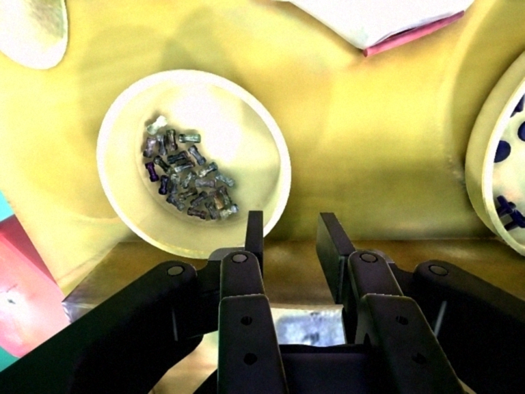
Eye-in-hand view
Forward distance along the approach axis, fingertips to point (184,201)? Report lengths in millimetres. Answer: 92 millimeters.
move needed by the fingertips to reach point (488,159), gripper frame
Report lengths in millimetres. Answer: Right by 129 millimeters; up by 22 millimeters; forward by 52 millimeters.
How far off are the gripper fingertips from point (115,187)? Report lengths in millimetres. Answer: 125 millimeters.
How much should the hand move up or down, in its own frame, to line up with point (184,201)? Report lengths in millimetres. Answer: Down by 22 millimeters.
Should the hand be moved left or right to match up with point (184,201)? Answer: Left.
